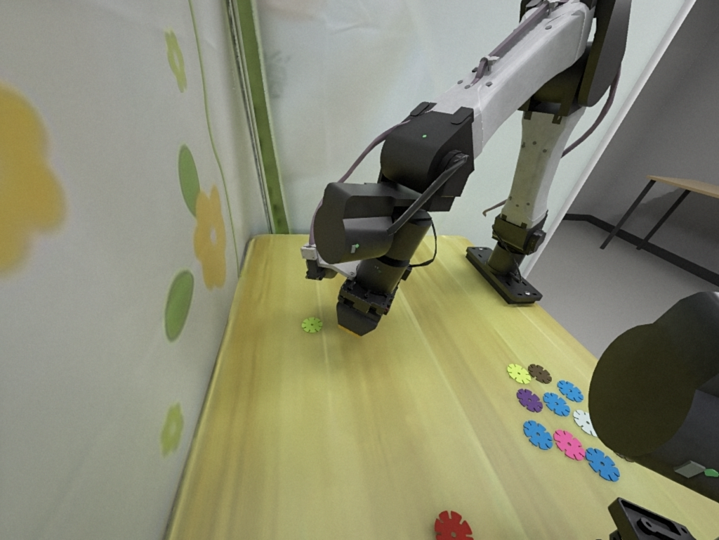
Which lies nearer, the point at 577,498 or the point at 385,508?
the point at 385,508

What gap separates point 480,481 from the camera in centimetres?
27.3

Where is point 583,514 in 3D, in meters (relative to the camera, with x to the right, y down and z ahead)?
(0.228, 0.248, 0.261)

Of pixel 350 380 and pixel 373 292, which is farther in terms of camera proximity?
pixel 350 380

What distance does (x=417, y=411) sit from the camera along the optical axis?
326 millimetres

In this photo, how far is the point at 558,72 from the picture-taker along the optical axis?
0.276 m

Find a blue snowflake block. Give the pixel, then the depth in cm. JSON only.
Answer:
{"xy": [560, 408], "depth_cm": 35.1}

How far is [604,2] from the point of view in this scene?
9.43 inches

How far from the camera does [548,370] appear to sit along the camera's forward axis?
40.4 centimetres

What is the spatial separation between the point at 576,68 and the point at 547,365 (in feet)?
1.331

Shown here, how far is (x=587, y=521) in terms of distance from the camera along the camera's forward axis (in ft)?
0.842

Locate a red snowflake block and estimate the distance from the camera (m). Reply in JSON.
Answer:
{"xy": [449, 526], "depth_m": 0.230}

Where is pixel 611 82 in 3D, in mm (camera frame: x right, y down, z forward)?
(323, -240, 328)

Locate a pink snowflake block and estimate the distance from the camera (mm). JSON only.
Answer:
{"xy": [564, 446], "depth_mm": 310}

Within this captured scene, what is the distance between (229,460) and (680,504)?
0.485 metres

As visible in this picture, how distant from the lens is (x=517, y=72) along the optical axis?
0.242 metres

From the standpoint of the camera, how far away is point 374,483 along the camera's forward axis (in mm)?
261

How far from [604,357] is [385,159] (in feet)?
0.748

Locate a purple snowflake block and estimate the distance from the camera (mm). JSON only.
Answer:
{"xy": [525, 401], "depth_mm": 353}

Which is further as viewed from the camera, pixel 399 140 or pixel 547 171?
pixel 547 171

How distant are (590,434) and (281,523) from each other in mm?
381
